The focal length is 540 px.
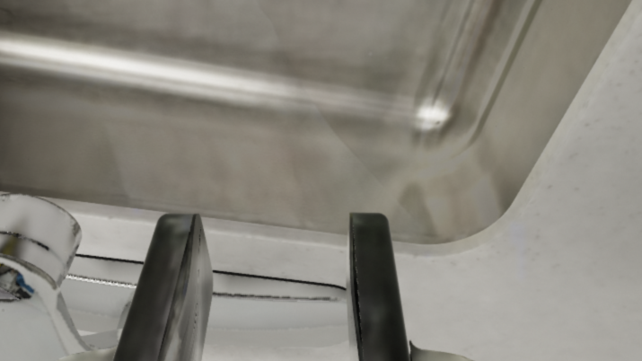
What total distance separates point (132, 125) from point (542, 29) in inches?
10.81

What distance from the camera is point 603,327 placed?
37.6cm

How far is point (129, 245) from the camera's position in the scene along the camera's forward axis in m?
0.32

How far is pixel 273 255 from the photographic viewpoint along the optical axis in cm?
32.4

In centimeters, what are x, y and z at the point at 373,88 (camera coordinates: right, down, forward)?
(4.0, -7.1, 42.0)

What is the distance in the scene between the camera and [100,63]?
1.315 ft

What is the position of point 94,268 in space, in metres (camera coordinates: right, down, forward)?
(-0.133, 0.051, 0.317)

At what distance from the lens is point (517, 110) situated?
33.2 centimetres

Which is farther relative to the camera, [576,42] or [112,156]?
[112,156]

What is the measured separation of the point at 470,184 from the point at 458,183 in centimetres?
1.0

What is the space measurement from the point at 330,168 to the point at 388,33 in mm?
106

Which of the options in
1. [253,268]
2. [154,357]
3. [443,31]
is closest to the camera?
[154,357]

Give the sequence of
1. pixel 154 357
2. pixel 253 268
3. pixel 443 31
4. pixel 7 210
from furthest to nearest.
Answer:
pixel 443 31, pixel 253 268, pixel 7 210, pixel 154 357

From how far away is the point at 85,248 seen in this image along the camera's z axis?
31.9cm

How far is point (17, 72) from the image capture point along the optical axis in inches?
15.47

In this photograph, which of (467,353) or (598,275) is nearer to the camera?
(598,275)

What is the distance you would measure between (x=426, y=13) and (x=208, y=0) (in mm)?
152

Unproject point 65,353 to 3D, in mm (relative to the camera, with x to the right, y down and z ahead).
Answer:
(-60, 40, 126)

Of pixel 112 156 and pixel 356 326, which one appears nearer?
pixel 356 326

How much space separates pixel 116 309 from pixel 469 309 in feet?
0.74

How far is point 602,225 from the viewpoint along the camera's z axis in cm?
30.7

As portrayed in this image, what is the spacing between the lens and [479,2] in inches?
14.56

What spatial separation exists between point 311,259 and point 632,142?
0.600ft
